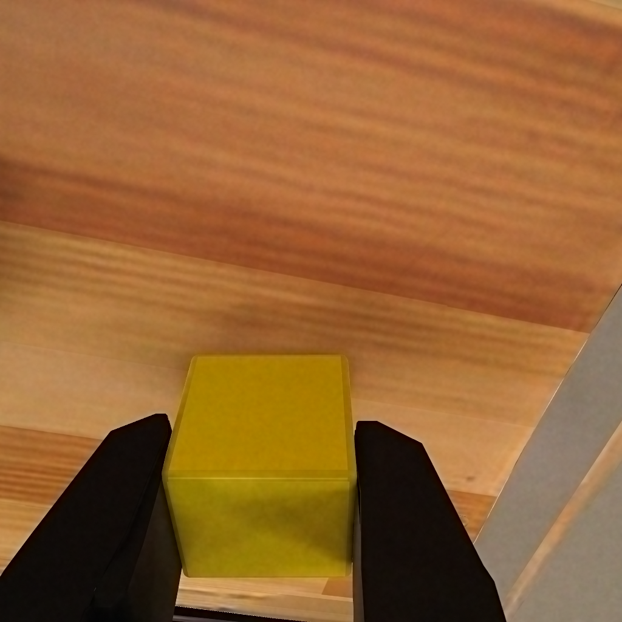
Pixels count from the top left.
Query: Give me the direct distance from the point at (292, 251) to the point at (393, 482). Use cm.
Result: 5.3
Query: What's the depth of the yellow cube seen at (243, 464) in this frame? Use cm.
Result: 8.6
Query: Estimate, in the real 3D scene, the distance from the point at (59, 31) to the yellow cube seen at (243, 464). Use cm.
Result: 7.7
